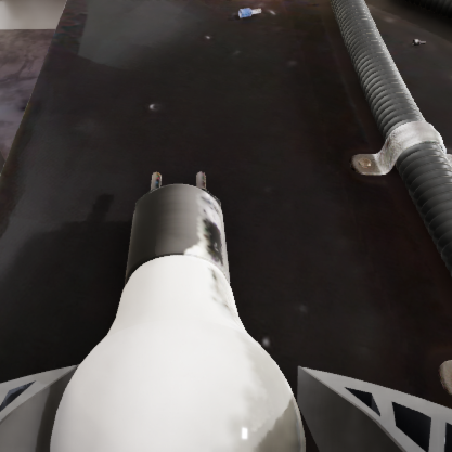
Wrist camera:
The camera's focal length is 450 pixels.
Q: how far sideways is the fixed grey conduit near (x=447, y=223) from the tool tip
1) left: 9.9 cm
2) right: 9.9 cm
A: 2
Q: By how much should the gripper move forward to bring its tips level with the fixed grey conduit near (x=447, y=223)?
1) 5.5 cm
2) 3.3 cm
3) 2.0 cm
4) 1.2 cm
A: 1
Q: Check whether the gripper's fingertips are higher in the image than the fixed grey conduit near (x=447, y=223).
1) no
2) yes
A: 1
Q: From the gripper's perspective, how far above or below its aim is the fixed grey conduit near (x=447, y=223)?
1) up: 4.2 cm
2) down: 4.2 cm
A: 1
